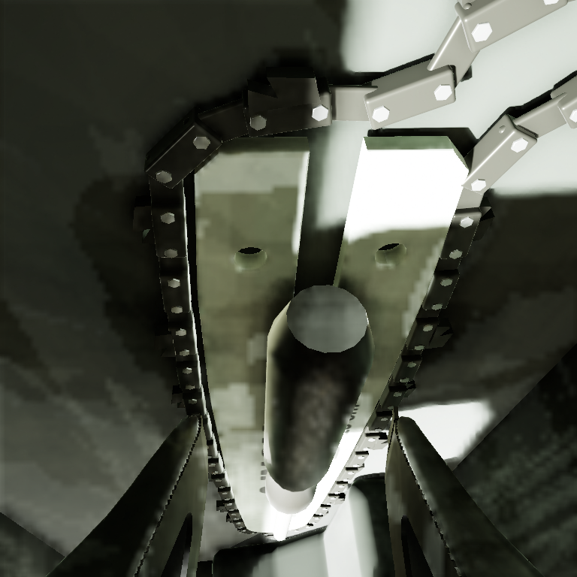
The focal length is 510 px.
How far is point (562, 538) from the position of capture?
4.63 inches

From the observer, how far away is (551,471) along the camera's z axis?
0.396 ft

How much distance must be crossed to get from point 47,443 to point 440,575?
94 mm

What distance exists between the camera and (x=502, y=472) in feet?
0.469

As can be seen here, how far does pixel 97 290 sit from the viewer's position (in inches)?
3.12

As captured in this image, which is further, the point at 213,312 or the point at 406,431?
the point at 406,431

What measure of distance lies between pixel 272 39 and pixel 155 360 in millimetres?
65

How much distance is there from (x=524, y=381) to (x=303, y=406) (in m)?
0.072

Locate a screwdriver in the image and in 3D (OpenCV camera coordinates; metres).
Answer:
(312, 355), at (0.003, 0.009, 0.067)

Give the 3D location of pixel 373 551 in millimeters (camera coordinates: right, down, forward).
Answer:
(26, 79, 154)

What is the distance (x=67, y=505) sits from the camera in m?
0.163

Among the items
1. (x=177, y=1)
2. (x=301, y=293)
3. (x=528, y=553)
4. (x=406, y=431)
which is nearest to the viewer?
(x=177, y=1)

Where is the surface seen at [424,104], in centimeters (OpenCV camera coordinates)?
(1.4, -1.9, 5.4)

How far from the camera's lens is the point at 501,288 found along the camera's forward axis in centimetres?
9.0

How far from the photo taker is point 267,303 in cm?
7.9

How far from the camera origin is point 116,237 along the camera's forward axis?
0.071m

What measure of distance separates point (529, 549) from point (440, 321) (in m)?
0.082

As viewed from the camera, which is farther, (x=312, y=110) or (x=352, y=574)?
(x=352, y=574)

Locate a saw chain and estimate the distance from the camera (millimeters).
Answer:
(291, 107), 52 millimeters
